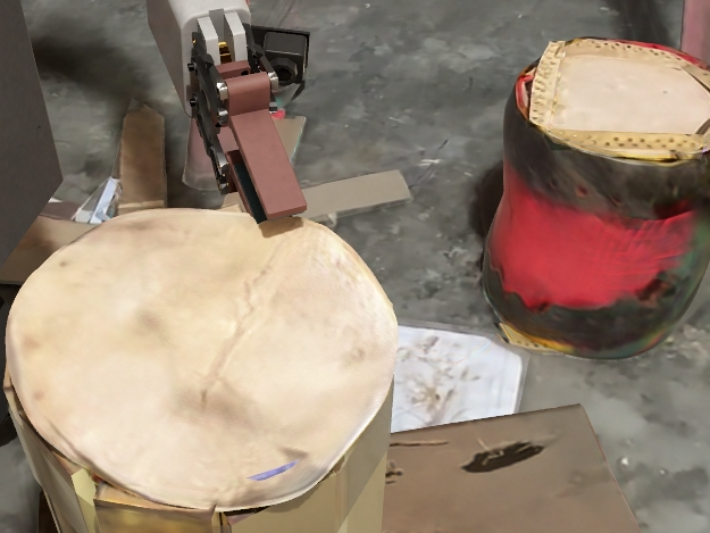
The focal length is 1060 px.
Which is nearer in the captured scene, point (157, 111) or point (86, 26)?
point (157, 111)

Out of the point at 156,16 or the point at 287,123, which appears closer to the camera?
the point at 156,16

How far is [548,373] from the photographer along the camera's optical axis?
2.961 feet

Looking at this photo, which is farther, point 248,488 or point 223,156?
point 223,156

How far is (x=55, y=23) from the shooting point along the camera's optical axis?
1.310 m

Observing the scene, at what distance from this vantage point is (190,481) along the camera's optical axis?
0.464m

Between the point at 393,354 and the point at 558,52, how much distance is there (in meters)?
0.434

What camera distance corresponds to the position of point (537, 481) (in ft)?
2.349

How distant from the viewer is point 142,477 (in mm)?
462

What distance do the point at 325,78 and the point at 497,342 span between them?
1.452ft

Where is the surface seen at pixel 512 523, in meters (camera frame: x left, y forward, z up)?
(-0.103, 0.693, -0.167)

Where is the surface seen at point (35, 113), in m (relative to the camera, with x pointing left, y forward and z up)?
(0.210, 0.704, 0.101)

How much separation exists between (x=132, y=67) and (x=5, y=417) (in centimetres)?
56.6

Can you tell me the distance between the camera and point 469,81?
1.220 meters

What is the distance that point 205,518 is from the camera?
0.454 meters

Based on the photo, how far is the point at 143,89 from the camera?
120.7cm

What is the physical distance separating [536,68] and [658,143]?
123 mm
